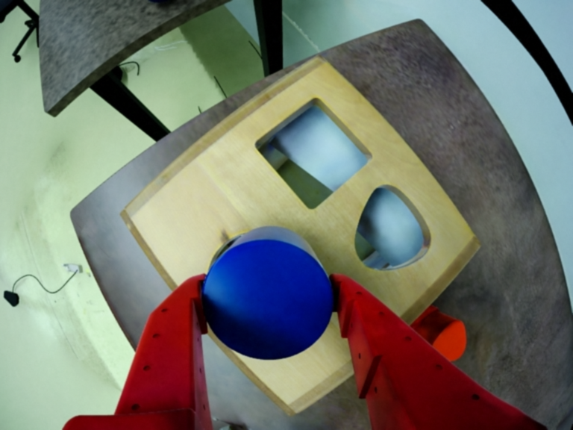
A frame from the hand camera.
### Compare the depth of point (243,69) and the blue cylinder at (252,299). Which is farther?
point (243,69)

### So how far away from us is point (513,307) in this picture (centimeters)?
25.5

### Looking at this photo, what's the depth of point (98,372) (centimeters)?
92.6

